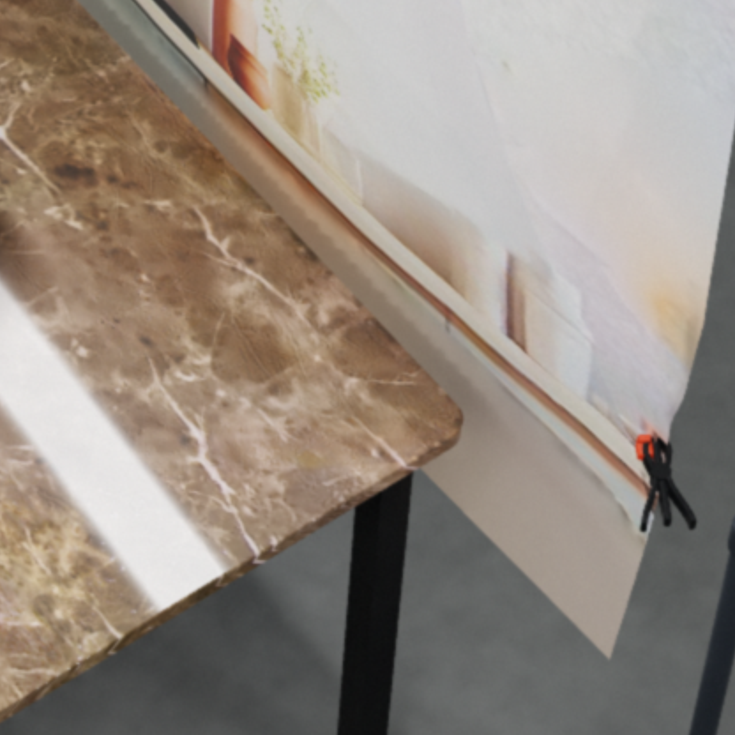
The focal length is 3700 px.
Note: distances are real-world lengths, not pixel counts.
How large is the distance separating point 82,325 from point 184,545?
286 mm

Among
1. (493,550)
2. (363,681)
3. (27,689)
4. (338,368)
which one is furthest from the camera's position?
(493,550)

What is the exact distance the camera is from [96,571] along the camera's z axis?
11.742 ft

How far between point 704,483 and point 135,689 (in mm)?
759

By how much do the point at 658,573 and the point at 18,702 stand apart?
1.22 meters

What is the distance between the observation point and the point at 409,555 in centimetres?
449.5

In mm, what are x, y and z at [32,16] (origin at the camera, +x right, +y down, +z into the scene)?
(-363, -380, 3999)

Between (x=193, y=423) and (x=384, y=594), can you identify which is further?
(x=384, y=594)

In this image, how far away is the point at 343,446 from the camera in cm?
368.1

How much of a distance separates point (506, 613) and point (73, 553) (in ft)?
3.21

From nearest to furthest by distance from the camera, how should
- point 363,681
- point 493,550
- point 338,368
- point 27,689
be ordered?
point 27,689
point 338,368
point 363,681
point 493,550

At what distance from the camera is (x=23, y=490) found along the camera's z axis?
3631mm

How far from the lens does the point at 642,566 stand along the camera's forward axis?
4502mm

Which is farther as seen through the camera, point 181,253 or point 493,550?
point 493,550

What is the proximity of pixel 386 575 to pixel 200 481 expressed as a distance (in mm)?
341

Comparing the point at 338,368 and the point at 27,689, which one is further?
the point at 338,368

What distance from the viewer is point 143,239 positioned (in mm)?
3824

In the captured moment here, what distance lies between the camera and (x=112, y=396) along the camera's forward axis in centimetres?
370.3

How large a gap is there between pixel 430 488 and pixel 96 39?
84.6 cm

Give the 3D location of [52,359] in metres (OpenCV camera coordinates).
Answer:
(-0.317, -0.008, 3.727)

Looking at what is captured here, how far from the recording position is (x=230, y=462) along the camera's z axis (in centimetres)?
366.3

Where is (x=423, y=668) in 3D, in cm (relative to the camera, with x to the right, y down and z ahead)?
(6.6, 35.7, 440.1)

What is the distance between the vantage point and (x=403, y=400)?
3717mm
